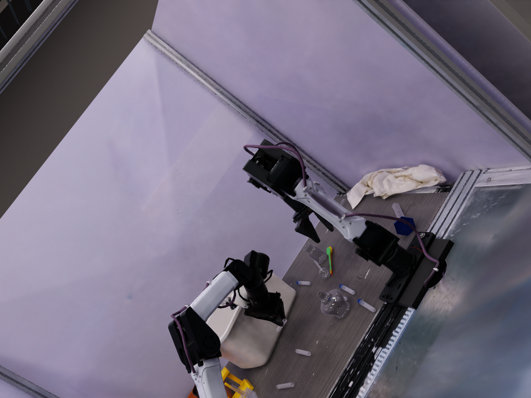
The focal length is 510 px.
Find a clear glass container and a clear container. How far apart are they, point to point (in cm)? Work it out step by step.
Clear glass container: at (334, 298), depth ≈ 136.7 cm
Clear container: at (320, 254), depth ≈ 170.7 cm
Difference in the image plane ≈ 8.1 cm
Depth difference = 170.7 - 136.7 = 34.0 cm
Distance = sqrt(difference in the image plane^2 + depth difference^2) = sqrt(8.1^2 + 34.0^2) = 35.0 cm
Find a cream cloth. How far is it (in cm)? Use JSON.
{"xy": [408, 178], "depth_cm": 150.5}
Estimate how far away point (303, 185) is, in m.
1.182
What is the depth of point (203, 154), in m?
1.897
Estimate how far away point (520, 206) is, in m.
1.070
